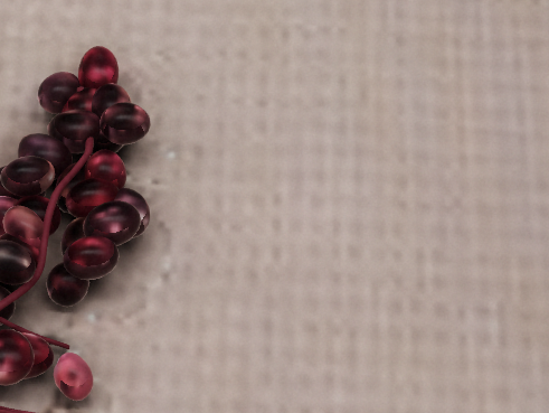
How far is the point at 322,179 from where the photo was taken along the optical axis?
3.039 feet

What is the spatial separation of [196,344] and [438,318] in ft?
0.313

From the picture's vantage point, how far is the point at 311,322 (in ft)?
2.919

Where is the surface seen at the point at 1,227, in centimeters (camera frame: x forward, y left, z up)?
(88.4, 10.5, -0.8)

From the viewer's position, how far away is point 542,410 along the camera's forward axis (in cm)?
87.9

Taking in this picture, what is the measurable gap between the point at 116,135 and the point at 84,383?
10.6cm

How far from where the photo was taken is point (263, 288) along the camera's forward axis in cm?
89.6

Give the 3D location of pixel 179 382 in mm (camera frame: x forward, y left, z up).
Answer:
(870, 36, -66)

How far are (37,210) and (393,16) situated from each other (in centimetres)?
19.0

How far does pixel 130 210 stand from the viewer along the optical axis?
2.875ft

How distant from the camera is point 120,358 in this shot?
0.873 metres

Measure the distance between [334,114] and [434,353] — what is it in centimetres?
11.5

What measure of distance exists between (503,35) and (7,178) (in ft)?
0.751

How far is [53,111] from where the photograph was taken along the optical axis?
92.2 centimetres

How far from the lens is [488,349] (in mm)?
891

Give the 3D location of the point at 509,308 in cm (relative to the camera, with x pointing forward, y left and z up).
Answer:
(90.2, -9.1, -4.0)

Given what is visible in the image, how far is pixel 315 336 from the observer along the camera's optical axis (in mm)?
887
